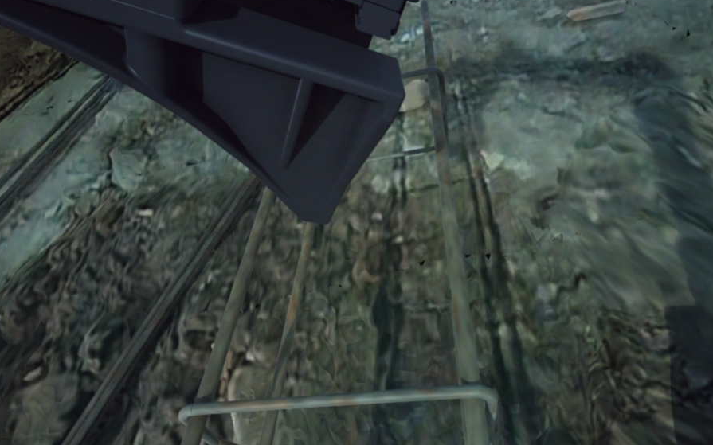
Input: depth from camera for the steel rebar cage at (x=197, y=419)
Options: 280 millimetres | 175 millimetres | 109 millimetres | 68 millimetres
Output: 175 millimetres
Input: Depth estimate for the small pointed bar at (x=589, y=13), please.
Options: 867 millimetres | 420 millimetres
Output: 867 millimetres
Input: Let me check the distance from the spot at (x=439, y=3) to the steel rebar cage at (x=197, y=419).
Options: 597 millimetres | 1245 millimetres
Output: 1245 millimetres
